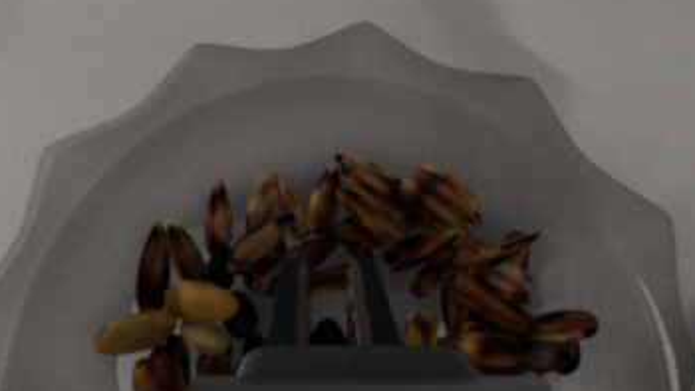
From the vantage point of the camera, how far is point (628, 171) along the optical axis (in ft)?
0.696

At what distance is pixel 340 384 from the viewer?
4.6 centimetres

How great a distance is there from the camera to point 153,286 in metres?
0.175

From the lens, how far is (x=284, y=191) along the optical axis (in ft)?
0.609

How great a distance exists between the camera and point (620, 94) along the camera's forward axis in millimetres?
218

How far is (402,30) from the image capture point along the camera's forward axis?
217 millimetres

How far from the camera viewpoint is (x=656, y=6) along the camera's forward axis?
226 mm

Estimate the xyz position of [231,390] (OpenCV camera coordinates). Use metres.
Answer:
(-0.009, 0.014, 0.045)

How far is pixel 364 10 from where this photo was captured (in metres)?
0.218

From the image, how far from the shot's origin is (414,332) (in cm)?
18.0
